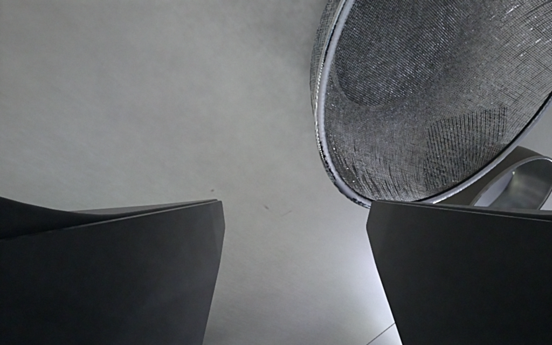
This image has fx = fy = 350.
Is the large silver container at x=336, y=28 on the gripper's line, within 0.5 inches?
no
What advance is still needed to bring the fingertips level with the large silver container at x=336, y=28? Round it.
4 inches
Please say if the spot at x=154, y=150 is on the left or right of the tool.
left
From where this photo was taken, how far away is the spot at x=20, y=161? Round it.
9 inches
